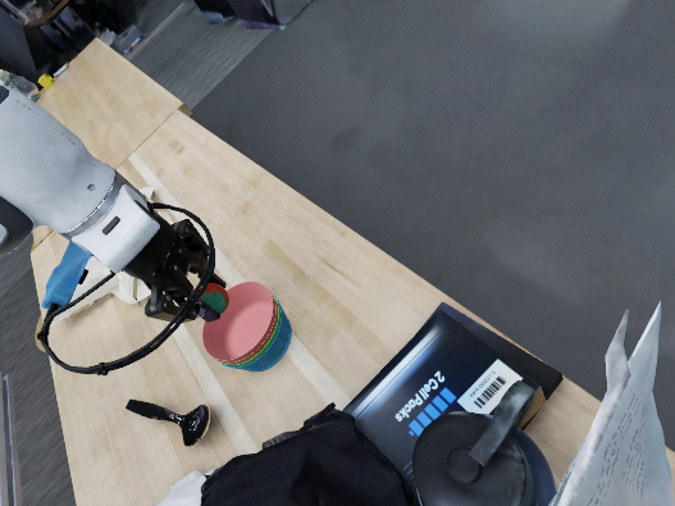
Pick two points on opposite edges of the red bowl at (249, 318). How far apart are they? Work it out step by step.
Physical size ~ 11.9 cm
Edges: (215, 358), (266, 287)
Size in the image = sqrt((266 - 215)**2 + (358 - 287)**2) = 87 px
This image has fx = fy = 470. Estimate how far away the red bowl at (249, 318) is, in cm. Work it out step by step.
Depth = focal length * physical size / size in the image = 470 * 11.9 / 87 = 64.3 cm
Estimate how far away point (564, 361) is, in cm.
137.2
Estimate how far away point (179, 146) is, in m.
1.207
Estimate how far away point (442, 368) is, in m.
0.469
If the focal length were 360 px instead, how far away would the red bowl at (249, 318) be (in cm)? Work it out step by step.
Depth = focal length * physical size / size in the image = 360 * 11.9 / 87 = 49.2 cm
